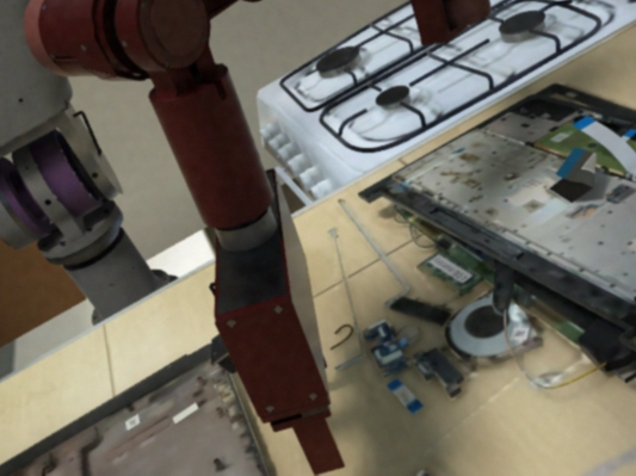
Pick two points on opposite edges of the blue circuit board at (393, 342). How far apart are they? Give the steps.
Physical size ≈ 4.4 cm
Edges: (372, 353), (418, 330)
Apparent size = √((418 - 372)² + (353 - 330)²) = 51 px
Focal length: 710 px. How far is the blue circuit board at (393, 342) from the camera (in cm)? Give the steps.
Distance from the camera = focal length · physical size / apparent size = 710 · 4.4 / 51 = 61.3 cm
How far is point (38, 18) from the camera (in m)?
0.400
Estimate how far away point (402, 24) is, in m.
1.465
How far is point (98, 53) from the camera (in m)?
0.377
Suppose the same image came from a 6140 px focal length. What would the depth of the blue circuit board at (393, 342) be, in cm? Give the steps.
Distance from the camera = focal length · physical size / apparent size = 6140 · 4.4 / 51 = 529.7 cm
